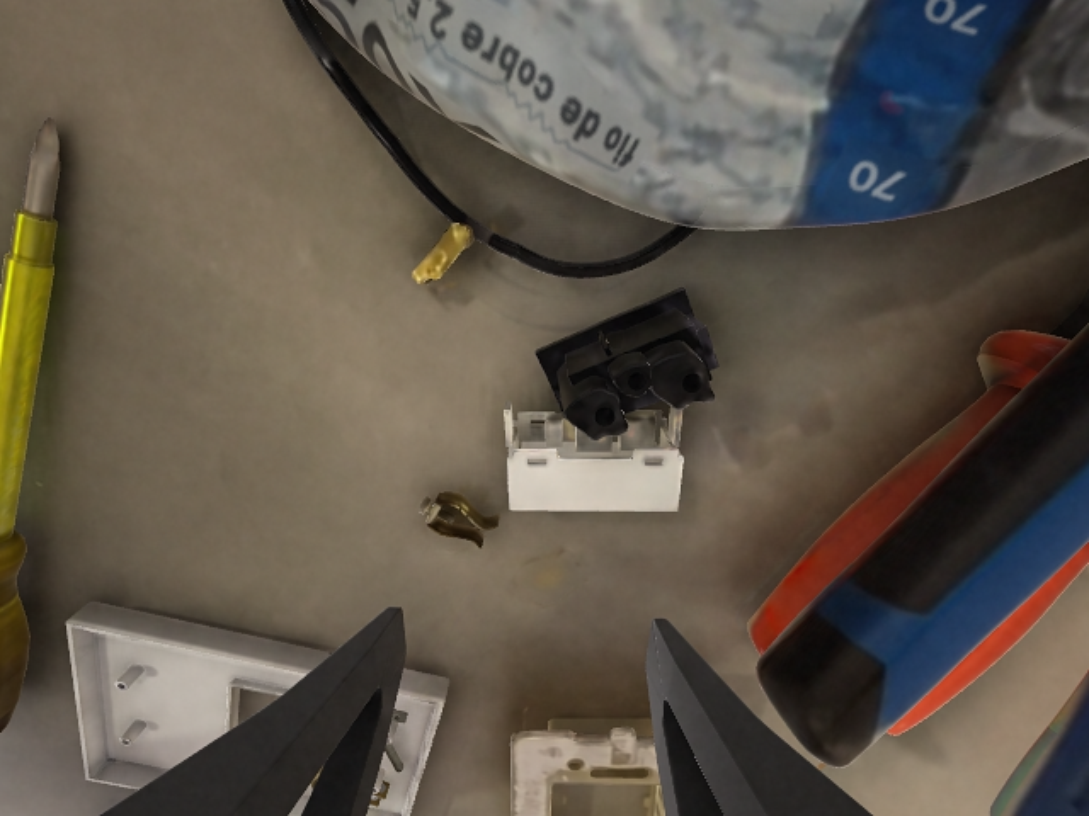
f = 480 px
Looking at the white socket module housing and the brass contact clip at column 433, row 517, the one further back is the brass contact clip.
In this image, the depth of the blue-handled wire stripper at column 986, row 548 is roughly 8 centimetres.
